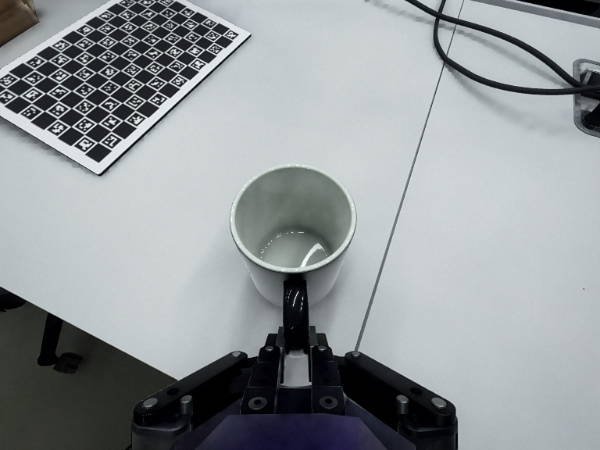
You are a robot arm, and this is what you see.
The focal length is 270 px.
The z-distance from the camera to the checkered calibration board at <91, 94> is 34.0 cm.
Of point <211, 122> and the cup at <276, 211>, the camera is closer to the cup at <276, 211>.
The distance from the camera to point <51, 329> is 80.0 cm.
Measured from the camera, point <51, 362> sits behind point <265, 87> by 42.3 cm.
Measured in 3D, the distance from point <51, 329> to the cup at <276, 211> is 95.8 cm.
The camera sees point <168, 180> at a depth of 30.4 cm.
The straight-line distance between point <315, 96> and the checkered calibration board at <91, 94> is 28.2 cm.
